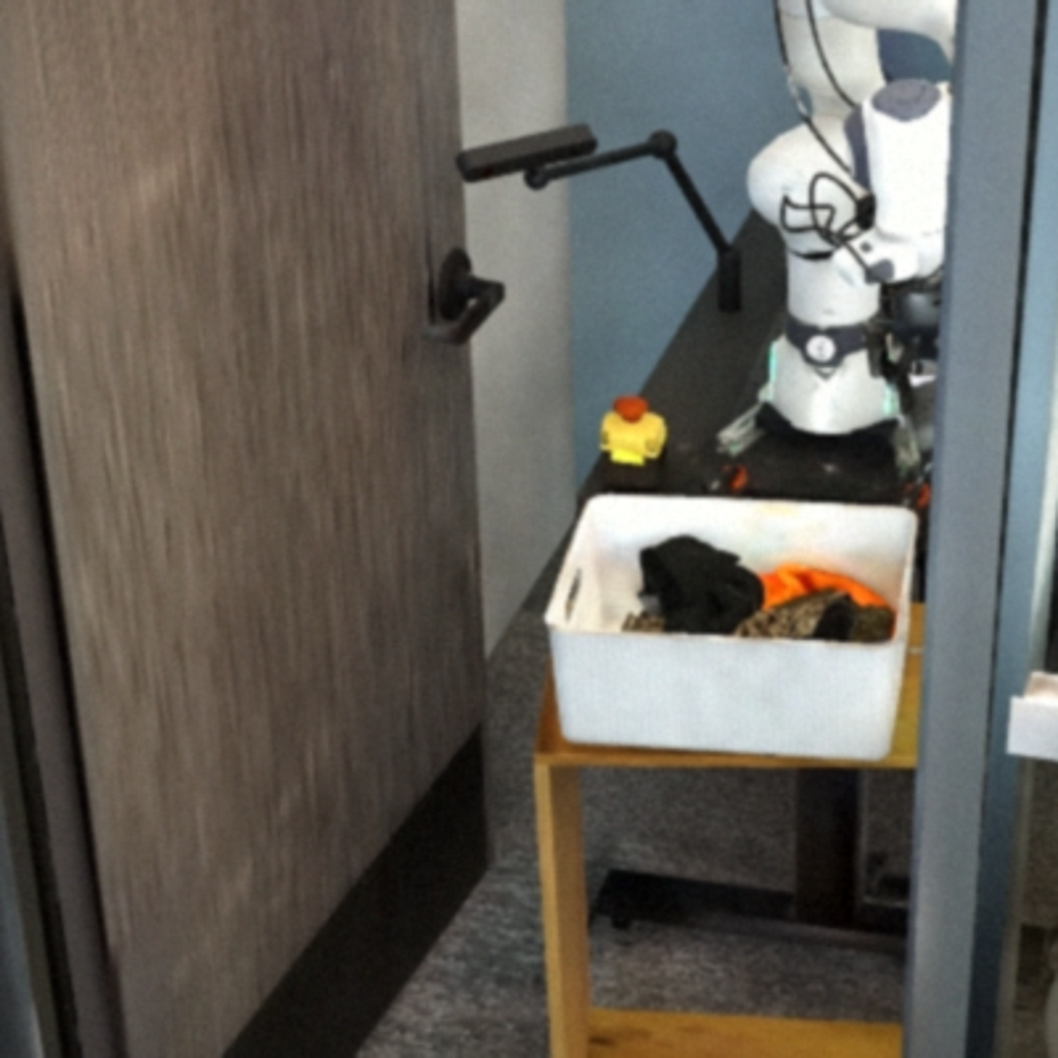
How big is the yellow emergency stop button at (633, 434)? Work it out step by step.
Actual size: about 11.1 cm
Opposite edges: (633, 396), (633, 486)
Apparent size = 486 - 396 = 90 px
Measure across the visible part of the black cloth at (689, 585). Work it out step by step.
Actual size: about 14.1 cm
Opposite edges: (643, 585), (764, 585)
Apparent size = 764 - 643 = 121 px
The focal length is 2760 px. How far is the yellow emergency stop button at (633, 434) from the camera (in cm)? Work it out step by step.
Depth = focal length * actual size / apparent size = 2760 * 11.1 / 90 = 340.4 cm
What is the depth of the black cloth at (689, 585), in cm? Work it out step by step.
Depth = focal length * actual size / apparent size = 2760 * 14.1 / 121 = 321.6 cm
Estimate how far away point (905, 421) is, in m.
3.435
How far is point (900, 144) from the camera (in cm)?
266.0
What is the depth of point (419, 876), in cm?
369.0
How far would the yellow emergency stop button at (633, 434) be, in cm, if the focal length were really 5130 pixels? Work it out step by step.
Depth = focal length * actual size / apparent size = 5130 * 11.1 / 90 = 632.7 cm
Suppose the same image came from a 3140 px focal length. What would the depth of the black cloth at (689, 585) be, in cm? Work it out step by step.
Depth = focal length * actual size / apparent size = 3140 * 14.1 / 121 = 365.9 cm
